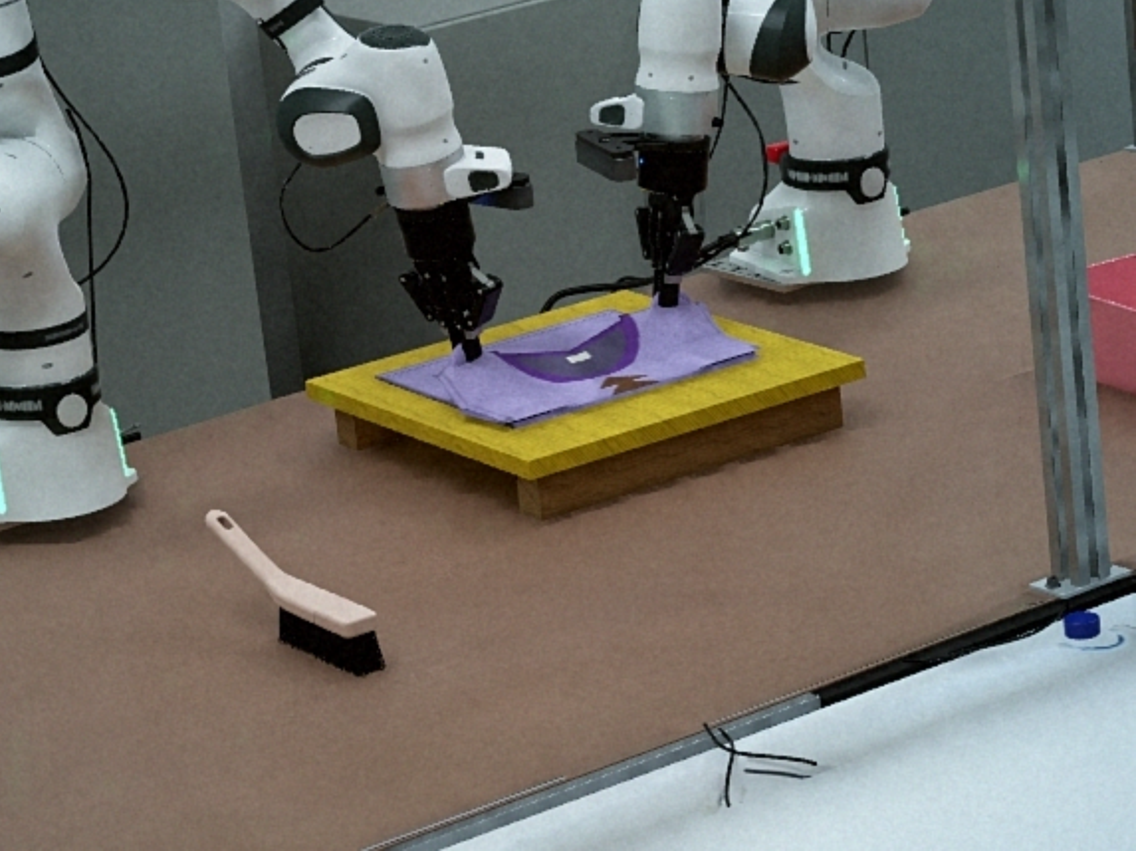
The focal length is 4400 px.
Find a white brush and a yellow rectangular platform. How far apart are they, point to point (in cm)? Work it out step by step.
White brush: at (341, 625), depth ≈ 403.1 cm
Yellow rectangular platform: at (625, 449), depth ≈ 443.2 cm
Gap in the image plane ≈ 31.2 cm
Depth gap = 443.2 − 403.1 = 40.1 cm
Total distance = √(gap in the image plane² + depth gap²) = √(31.2² + 40.1²) = 50.8 cm
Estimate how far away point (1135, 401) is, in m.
4.575
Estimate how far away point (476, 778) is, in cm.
376.7
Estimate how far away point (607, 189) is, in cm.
647.7
